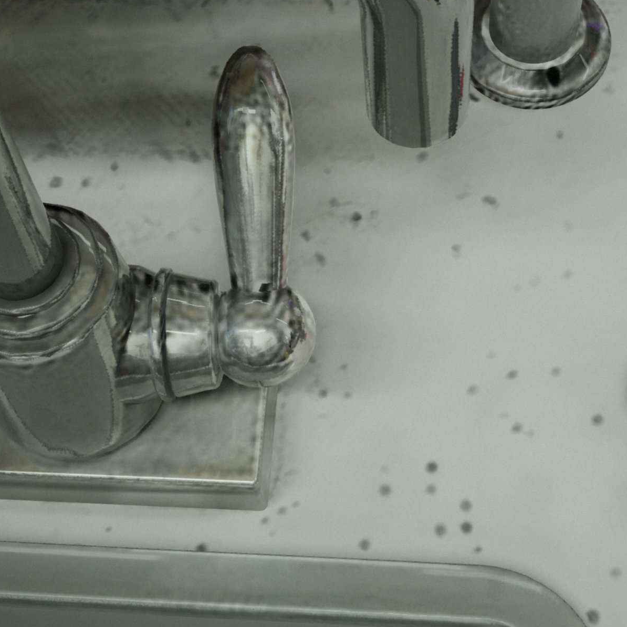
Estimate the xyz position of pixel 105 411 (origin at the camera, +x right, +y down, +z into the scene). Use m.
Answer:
(-0.046, 0.022, 0.303)

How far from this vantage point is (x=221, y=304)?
0.30 metres

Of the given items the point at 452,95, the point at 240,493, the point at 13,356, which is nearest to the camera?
the point at 452,95

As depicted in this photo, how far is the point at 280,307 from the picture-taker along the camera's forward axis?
29.8 centimetres

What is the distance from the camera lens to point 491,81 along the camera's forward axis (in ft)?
1.24

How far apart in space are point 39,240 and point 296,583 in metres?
0.11

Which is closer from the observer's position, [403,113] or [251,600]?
[403,113]

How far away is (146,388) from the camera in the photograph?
0.988 ft

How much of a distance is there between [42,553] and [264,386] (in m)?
0.07

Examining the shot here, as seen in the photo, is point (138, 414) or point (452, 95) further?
point (138, 414)

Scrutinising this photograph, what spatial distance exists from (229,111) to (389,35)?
0.09 m

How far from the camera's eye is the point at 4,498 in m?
0.34

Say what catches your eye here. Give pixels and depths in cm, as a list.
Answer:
- tap lever [263, 348]: 29.6 cm
- tap spout [397, 34]: 20.8 cm

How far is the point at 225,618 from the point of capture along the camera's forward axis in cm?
32.0

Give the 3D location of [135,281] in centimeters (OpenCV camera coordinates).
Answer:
(-3.9, -0.7, 30.0)

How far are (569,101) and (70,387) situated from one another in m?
0.17

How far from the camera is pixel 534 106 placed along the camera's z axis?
1.234ft

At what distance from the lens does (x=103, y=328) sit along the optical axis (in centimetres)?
28.3
